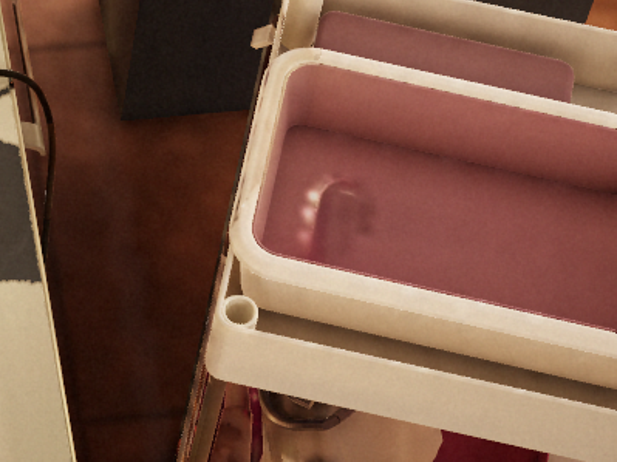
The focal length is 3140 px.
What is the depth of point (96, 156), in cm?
266.4
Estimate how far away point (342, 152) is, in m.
1.630
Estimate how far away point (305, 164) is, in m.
1.625
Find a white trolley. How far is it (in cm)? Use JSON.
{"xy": [523, 414], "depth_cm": 152.7}
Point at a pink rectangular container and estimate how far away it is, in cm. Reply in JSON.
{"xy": [518, 280], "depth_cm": 159.4}
